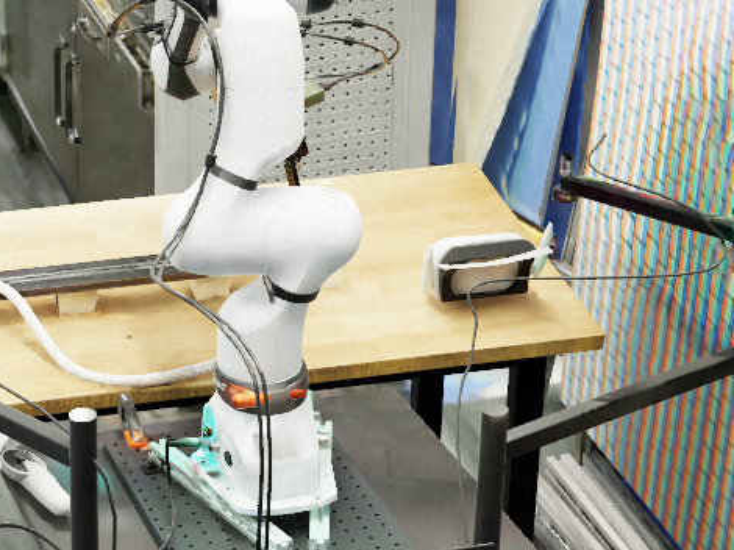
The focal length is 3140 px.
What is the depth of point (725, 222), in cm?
425.8
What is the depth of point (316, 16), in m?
5.49
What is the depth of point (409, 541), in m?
4.09
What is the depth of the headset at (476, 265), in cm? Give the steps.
True size ≈ 19.1 cm
Endpoints: (421, 274), (548, 255)
Apparent size = √((548 − 421)² + (274 − 255)²) = 128 px
Distance from the camera = focal length × true size / apparent size = 3140 × 19.1 / 128 = 468.5 cm
